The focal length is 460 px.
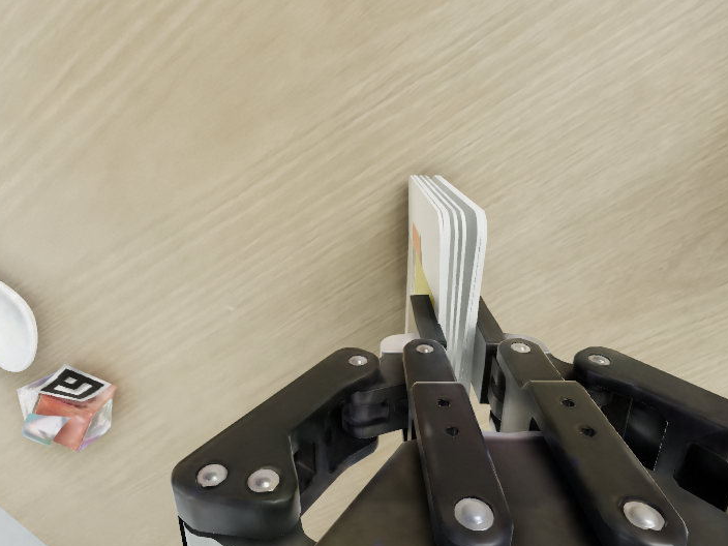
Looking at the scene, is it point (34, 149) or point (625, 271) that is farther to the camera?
point (625, 271)

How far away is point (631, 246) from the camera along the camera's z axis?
0.795ft

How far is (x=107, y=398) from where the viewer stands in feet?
0.844

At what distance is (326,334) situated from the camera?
10.17 inches

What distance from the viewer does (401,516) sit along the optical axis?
0.076m

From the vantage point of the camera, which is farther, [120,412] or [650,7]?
[120,412]

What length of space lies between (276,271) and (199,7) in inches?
5.01

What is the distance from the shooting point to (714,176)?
0.756 feet

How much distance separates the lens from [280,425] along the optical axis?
9.5 cm

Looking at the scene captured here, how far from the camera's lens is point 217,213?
235 millimetres

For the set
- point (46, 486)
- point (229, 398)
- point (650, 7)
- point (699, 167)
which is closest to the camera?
point (650, 7)

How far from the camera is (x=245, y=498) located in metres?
0.076

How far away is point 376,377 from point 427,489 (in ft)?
0.135

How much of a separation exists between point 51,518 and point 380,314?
269mm

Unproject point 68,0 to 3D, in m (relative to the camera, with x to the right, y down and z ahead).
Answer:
(-0.131, -0.121, 0.202)

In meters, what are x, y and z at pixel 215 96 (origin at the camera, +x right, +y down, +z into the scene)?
(-0.070, -0.083, 0.216)

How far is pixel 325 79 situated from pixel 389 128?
0.038m
